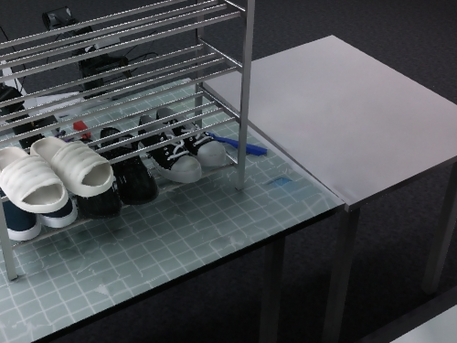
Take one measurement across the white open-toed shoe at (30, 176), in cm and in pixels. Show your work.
Actual size ≈ 11.0 cm
Endpoints: (7, 196), (47, 164)
Apparent size = √((47 − 7)² + (196 − 164)²) = 51 px
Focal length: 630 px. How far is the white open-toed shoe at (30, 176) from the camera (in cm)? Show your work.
Depth = focal length × actual size ÷ apparent size = 630 × 11.0 ÷ 51 = 135.9 cm
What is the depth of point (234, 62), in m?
1.54
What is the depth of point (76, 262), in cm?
151.9
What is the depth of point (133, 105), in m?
2.11
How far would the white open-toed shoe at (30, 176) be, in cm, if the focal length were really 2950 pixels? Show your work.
Depth = focal length × actual size ÷ apparent size = 2950 × 11.0 ÷ 51 = 636.3 cm
